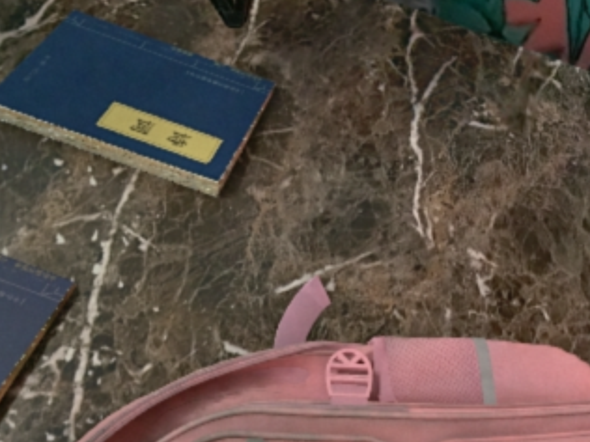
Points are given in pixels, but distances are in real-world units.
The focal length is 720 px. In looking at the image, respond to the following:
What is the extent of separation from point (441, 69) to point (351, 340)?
310 millimetres

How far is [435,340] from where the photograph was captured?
1.656 feet

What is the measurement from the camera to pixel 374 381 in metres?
0.498

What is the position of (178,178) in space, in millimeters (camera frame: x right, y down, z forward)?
(-89, -34, 583)

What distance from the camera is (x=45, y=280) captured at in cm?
52.2

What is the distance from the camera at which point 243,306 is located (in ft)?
1.759

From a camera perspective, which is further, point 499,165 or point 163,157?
point 499,165

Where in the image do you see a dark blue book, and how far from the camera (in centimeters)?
(77, 88), 60.8 centimeters

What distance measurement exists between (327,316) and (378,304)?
0.132 ft

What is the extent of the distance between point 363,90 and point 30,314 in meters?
0.339

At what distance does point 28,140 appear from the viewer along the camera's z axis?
0.593 metres

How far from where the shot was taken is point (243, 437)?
1.446 feet

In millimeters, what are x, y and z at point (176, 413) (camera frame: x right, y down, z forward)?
(-73, 121, 477)

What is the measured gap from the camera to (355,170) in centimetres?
61.7

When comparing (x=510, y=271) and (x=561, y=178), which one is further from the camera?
(x=561, y=178)

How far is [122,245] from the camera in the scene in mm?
552

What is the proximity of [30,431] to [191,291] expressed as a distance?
13.2 centimetres
